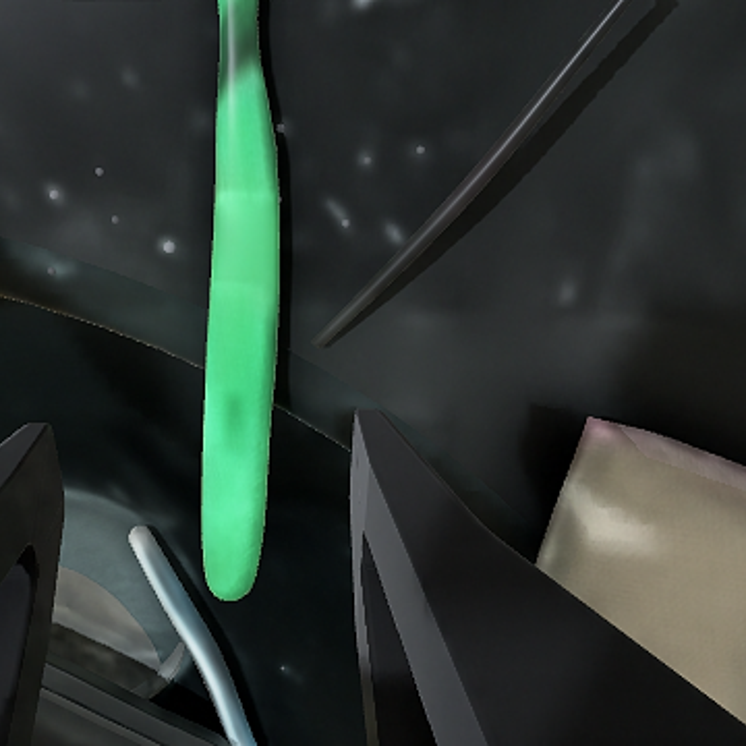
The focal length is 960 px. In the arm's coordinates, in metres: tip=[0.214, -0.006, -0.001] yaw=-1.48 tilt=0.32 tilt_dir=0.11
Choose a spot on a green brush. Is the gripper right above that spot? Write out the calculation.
Green brush: pixel (253, 183)
Going straight down, the gripper lands at: (233, 296)
Error right in the picture ≈ 0.004 m
Error up in the picture ≈ 0.023 m
Picture right, in the arm's axes = (cos(yaw), sin(yaw)) = (cos(-1.48), sin(-1.48)) = (0.091, -0.996)
Picture up, in the arm's axes = (-sin(yaw), cos(yaw)) = (0.996, 0.091)
Move = error right × picture right + error up × picture up = 0.004 × (0.091, -0.996) + 0.023 × (0.996, 0.091) = (0.023, -0.002) m
New position = tip + move = (0.214, -0.006) + (0.023, -0.002) = (0.237, -0.008) m
Length of the move = √(0.023² + (-0.002)²) = 0.023 m
Lined up (within 0.02 m)? 0.023 ≥ 0.02, so no
